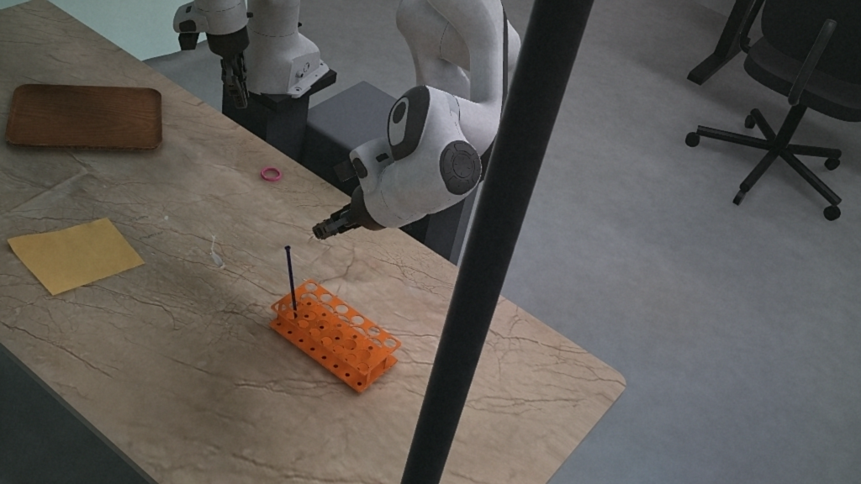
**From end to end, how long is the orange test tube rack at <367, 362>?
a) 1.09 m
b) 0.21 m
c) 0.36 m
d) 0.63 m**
b

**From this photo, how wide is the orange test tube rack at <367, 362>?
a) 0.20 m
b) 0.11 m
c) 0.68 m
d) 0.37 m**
b

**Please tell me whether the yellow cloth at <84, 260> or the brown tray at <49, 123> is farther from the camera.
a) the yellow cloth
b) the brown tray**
b

